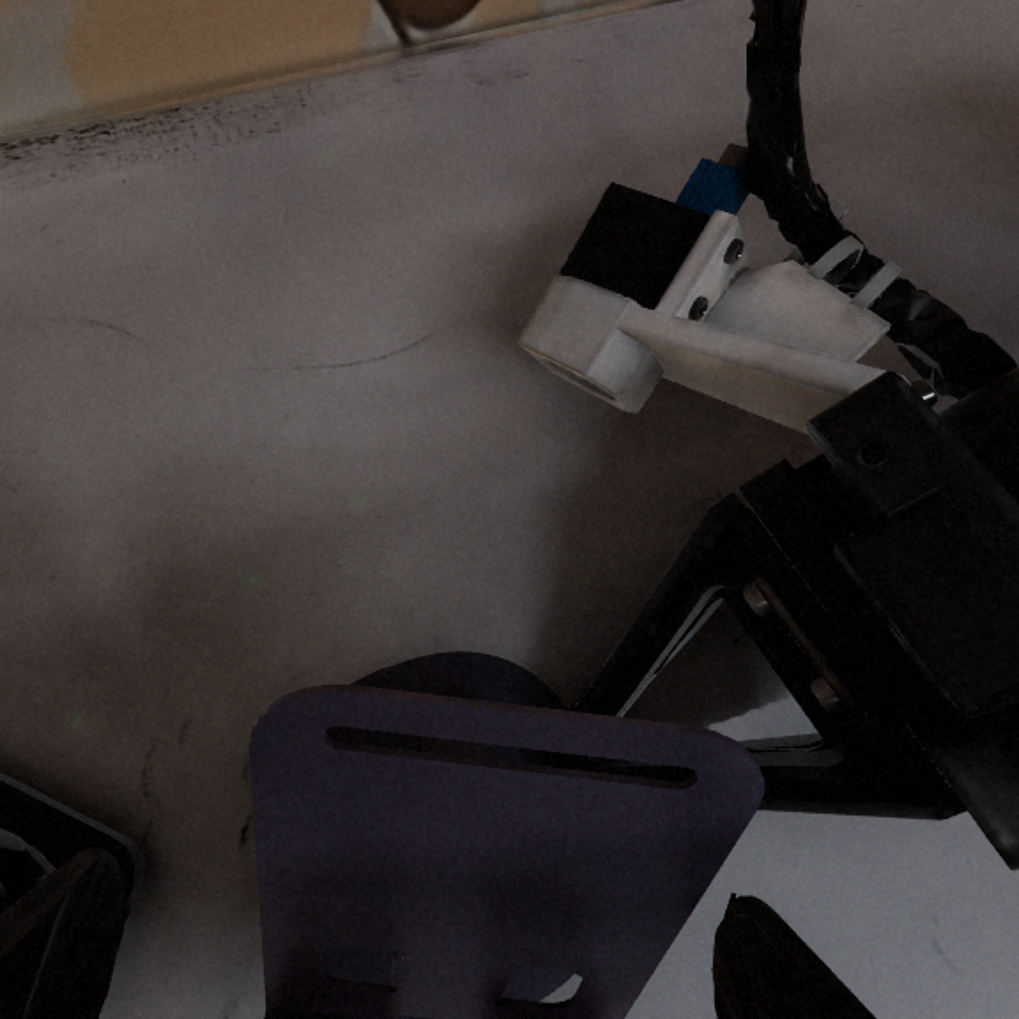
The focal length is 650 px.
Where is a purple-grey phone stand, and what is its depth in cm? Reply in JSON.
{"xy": [460, 908], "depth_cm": 8.8}
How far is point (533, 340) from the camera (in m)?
0.16
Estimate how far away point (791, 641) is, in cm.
13.5
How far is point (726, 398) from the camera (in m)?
0.17
